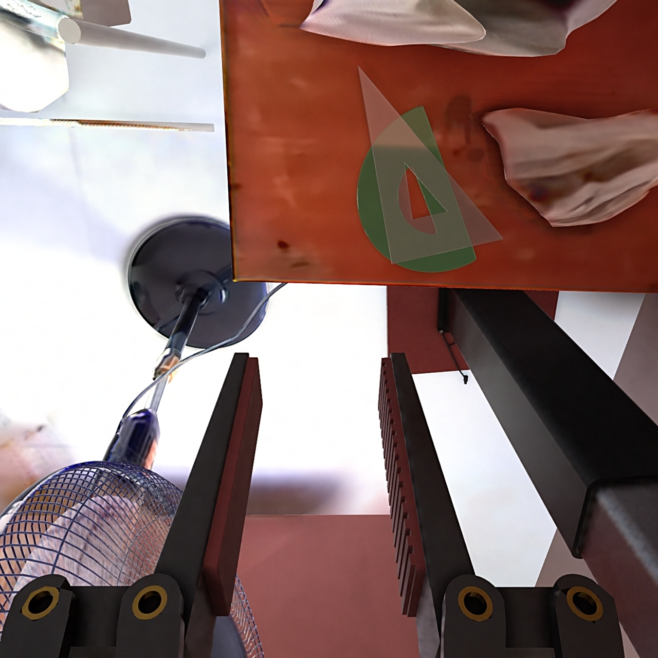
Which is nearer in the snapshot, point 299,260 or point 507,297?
point 299,260

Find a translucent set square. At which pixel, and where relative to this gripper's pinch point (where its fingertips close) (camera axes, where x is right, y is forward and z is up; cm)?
(393,189), offset (4.1, 13.0, 10.1)

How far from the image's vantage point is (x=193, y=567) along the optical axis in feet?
0.321

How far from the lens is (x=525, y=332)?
981 millimetres

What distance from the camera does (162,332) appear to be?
1330 mm

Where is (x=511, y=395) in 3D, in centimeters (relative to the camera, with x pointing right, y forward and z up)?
(33.1, 88.6, -12.1)

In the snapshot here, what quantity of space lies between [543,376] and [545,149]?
2.179 feet

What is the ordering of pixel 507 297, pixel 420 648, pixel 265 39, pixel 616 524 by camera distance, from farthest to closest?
pixel 507 297 > pixel 616 524 > pixel 265 39 > pixel 420 648

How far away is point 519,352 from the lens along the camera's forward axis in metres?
0.917

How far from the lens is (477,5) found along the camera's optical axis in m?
0.197

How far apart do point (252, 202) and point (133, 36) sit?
0.476 m

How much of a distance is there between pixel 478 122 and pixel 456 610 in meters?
0.264

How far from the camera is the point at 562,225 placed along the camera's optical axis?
29.6 cm

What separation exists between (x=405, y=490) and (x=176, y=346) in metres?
0.947

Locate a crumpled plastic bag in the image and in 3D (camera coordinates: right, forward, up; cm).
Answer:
(607, 153), at (14.0, 24.6, 8.8)

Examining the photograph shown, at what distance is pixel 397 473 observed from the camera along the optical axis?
0.121 metres

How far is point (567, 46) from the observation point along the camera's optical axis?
264mm

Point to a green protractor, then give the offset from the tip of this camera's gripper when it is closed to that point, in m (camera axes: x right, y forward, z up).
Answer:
[375, 221], offset (0.031, 0.141, 0.084)

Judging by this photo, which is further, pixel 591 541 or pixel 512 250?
pixel 591 541

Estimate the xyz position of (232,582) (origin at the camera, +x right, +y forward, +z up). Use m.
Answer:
(-0.023, 0.114, -0.059)
